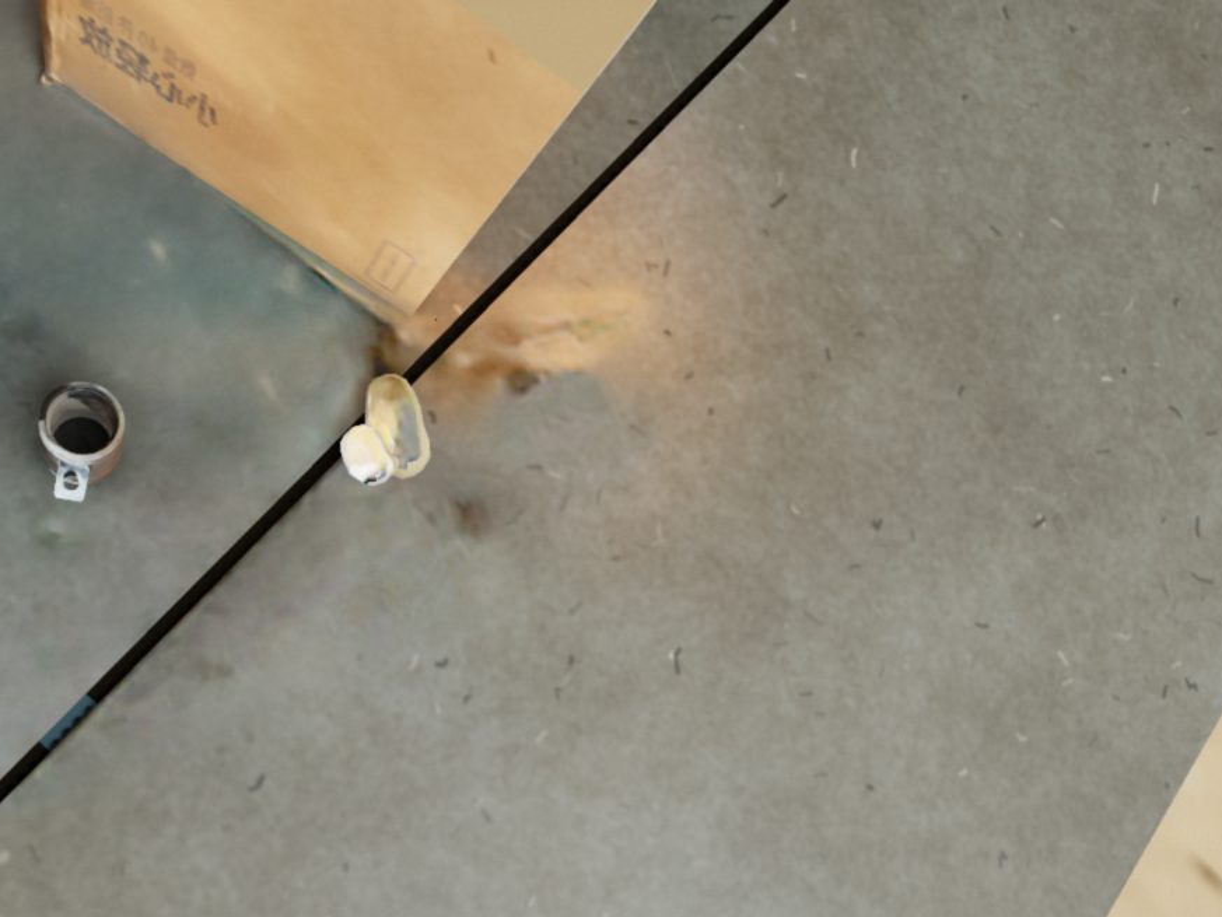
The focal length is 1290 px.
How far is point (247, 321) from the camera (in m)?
1.010
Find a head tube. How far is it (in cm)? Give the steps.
Position in the image: (77, 473)
Edges: (81, 380), (81, 500)
Apparent size = 500 - 380 = 120 px
True size ≈ 8.2 cm
Depth = focal length × true size / apparent size = 1290 × 8.2 / 120 = 88.1 cm
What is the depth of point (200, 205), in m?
1.012
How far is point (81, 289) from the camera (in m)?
0.976
